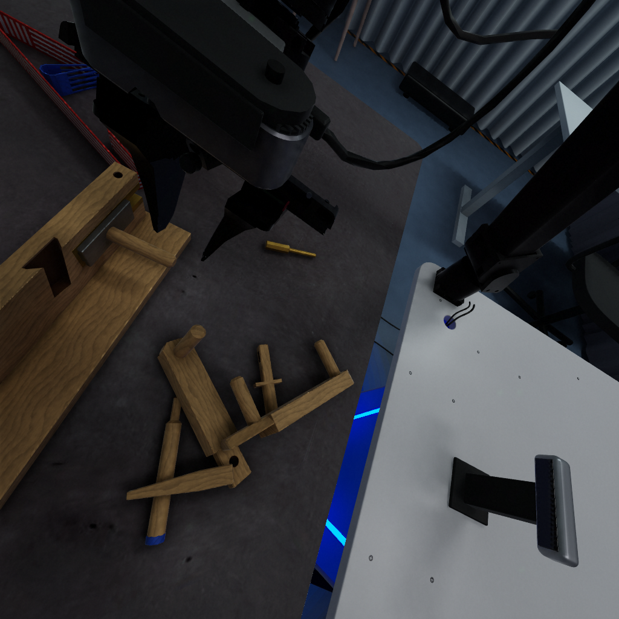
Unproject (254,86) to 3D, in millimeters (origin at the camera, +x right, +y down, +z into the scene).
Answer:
(-16, -64, 80)

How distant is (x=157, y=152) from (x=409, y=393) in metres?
0.387

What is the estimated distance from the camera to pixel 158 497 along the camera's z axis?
0.788 ft

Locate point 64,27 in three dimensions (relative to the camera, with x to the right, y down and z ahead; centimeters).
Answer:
(-12.5, -14.4, 14.2)

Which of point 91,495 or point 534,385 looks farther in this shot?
point 534,385

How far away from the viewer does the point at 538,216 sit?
0.299 m

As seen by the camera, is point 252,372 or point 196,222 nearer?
point 252,372

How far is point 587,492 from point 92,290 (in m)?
0.741

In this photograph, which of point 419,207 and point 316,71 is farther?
point 419,207

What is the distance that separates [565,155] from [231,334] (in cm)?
38.2

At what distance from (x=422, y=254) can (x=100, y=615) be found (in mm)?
1818

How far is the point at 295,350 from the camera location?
0.352m

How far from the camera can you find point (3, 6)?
38.6 cm

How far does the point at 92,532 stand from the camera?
0.747ft

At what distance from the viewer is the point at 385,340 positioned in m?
1.364

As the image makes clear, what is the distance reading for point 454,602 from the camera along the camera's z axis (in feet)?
1.009

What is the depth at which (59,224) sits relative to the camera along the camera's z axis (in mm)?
231
